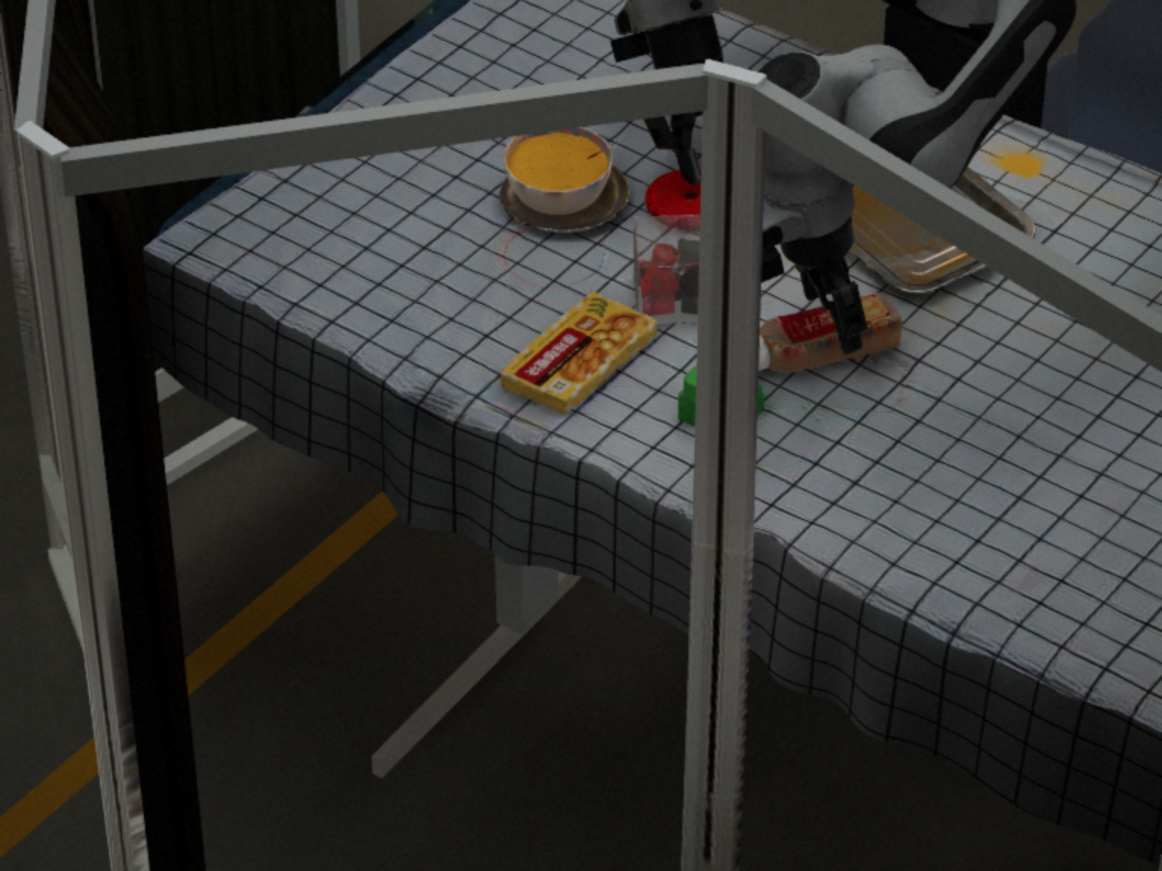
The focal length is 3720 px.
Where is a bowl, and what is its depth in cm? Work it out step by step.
Position in the image: (530, 195)
Edges: (508, 179), (612, 165)
Size in the image = sqrt((612 - 508)^2 + (179 - 165)^2) = 105 px
True size ≈ 11.6 cm
Distance from the camera = focal length * true size / size in the image = 3720 * 11.6 / 105 = 411.0 cm
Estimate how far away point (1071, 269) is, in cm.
276.6
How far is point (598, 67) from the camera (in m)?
4.192
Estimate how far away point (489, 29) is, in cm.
424.6
